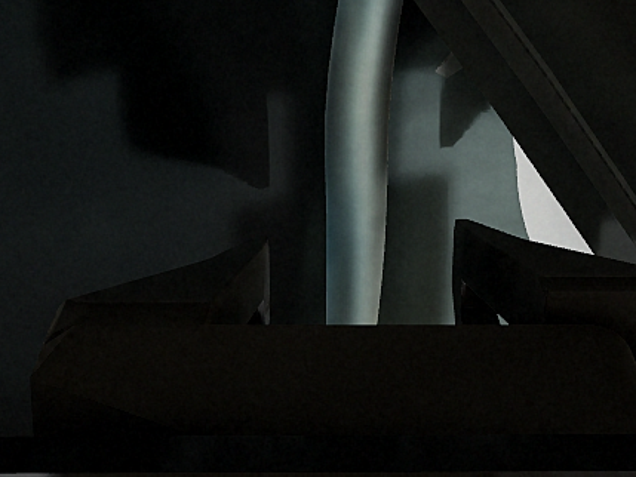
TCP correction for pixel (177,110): left: 0.035 meters, then up: 0.024 meters
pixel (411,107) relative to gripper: right: 0.011 meters, then up: 0.020 meters, then forward: 0.026 meters
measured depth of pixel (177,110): 0.229 meters
